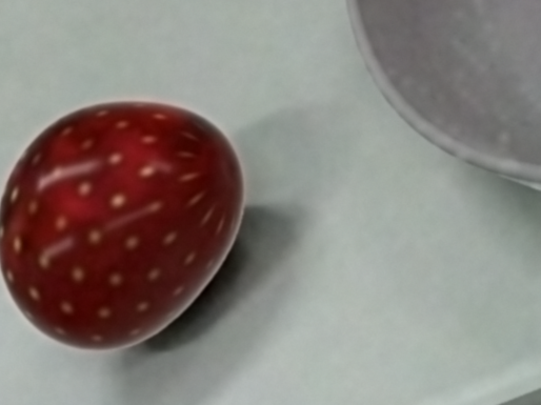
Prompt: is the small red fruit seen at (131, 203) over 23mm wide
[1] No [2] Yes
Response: [2]

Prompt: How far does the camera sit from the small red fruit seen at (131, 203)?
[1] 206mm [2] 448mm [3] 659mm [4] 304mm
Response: [3]

